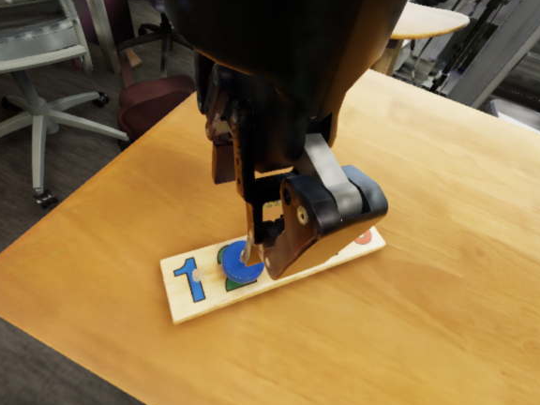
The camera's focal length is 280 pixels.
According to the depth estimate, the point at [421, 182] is 376 millimetres from the camera.
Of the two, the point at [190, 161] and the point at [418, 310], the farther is the point at [190, 161].
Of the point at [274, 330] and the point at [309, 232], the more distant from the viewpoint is the point at [274, 330].
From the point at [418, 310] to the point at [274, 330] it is 141 millimetres.
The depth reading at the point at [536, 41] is 1138 millimetres.
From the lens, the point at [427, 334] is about 254 millimetres away.
